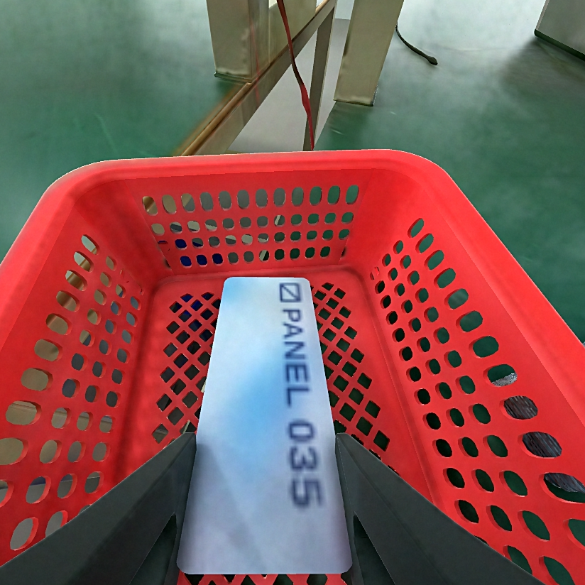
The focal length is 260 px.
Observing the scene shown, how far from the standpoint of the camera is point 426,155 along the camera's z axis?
227mm

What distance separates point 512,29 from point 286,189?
64.7 cm

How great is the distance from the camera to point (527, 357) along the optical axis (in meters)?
0.08

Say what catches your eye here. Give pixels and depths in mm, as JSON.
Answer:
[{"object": "white-blue panel", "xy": [257, 525], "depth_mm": 61}]

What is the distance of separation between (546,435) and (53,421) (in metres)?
0.26

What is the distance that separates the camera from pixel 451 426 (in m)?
0.10

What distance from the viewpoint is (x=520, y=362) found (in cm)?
8.0

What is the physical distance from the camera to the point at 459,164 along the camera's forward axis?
0.732ft

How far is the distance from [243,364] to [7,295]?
0.225 ft

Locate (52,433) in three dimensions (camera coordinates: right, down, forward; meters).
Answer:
(-0.071, 0.040, 0.076)

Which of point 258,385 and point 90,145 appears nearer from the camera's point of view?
point 258,385

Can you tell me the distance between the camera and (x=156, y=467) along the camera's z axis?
49mm

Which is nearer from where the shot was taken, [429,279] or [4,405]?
[4,405]

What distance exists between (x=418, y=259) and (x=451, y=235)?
17 mm

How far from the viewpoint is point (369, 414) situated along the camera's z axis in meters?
0.12

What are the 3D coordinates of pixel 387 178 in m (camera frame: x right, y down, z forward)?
(0.040, -0.051, 0.115)

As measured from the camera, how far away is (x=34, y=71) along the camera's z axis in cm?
26.9

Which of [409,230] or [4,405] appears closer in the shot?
[4,405]
